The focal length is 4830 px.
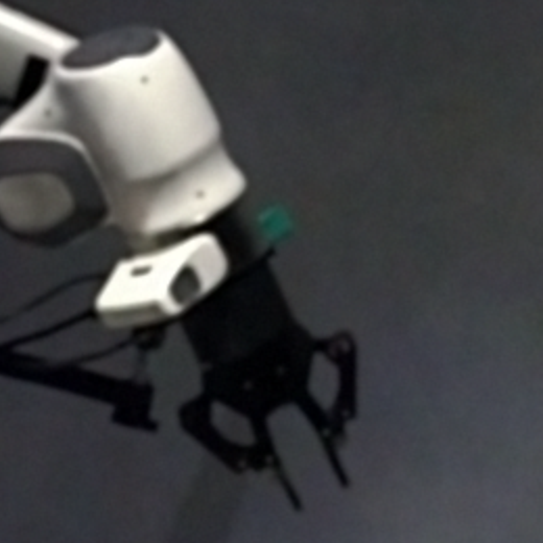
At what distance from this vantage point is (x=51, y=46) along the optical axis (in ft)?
11.197

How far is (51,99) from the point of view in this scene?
3289 mm

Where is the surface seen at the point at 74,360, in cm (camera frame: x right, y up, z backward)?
(-13.6, -6.1, -334.5)

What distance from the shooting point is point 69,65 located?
3.269m

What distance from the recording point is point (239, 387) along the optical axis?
10.943 ft

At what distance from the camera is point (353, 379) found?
3.339 m

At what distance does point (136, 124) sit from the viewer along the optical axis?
128.11 inches

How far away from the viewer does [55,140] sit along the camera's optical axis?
3287 millimetres

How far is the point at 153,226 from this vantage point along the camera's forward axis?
3.278 meters

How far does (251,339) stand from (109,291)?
0.338 feet

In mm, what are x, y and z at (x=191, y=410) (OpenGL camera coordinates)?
(-56, -96, -3340)

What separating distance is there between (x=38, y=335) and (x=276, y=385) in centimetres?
18.5

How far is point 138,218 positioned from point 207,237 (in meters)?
0.050

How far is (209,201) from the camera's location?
3276mm

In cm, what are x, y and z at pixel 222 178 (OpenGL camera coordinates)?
(-3.3, 6.3, -328.7)
